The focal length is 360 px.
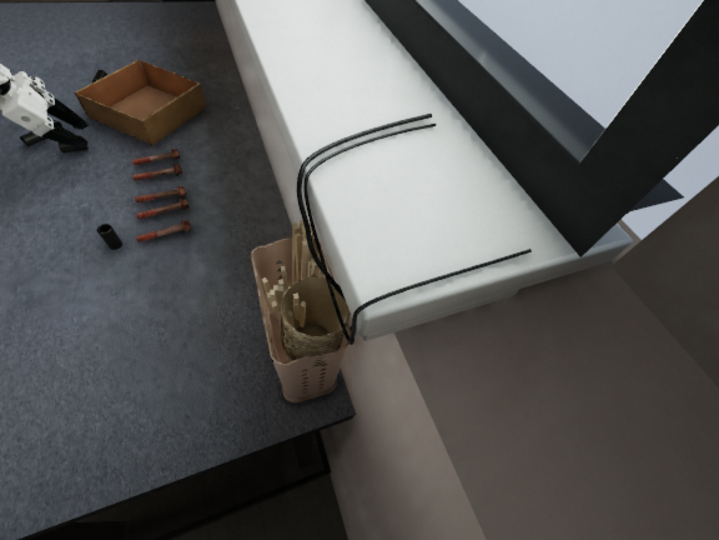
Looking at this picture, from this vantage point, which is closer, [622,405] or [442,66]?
[622,405]

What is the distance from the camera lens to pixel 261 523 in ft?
3.131

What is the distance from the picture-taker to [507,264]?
0.233 metres

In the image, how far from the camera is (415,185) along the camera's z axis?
0.873 feet

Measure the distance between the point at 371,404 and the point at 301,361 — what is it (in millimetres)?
87

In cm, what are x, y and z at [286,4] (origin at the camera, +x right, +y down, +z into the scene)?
(-8.6, -31.2, 42.1)

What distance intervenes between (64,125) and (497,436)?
0.833 metres

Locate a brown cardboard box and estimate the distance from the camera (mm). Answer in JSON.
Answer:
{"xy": [156, 100], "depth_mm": 713}

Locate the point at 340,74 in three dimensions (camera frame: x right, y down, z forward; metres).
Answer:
(-0.018, -0.189, 0.345)

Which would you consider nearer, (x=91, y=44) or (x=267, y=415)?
(x=267, y=415)

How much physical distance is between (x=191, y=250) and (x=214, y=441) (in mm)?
270

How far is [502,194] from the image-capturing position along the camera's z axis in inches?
10.69

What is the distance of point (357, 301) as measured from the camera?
0.206 m

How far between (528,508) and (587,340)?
0.393ft

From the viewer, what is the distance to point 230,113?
0.723 metres

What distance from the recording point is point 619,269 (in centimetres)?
28.2

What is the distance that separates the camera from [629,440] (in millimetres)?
210

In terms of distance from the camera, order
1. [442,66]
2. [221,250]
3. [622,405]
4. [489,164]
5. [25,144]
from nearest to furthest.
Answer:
[622,405], [489,164], [442,66], [221,250], [25,144]
